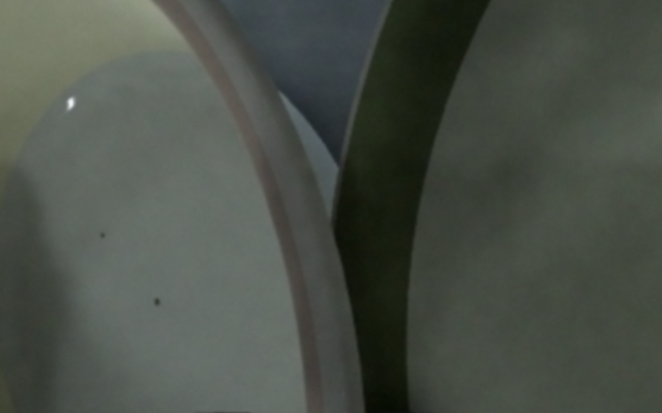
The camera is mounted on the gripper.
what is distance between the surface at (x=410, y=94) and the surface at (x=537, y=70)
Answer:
~3.5 centimeters
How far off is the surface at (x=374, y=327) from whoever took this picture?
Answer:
~19.7 centimeters
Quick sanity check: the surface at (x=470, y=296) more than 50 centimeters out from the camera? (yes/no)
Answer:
No
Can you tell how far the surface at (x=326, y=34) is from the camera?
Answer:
~32.0 centimeters
